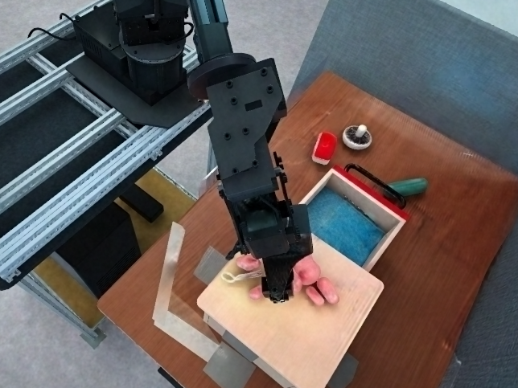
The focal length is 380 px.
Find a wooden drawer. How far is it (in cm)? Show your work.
Location: (383, 214)
Edges: (323, 177), (391, 240)
Span in pixels = √((391 - 323)² + (240 - 177)²) = 93 px
True span ≈ 11.8 cm
Distance = focal length · true span / span in pixels = 380 · 11.8 / 93 = 48.2 cm
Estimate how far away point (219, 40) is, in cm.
25.9
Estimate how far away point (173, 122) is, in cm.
60.8
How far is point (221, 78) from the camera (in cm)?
25.0
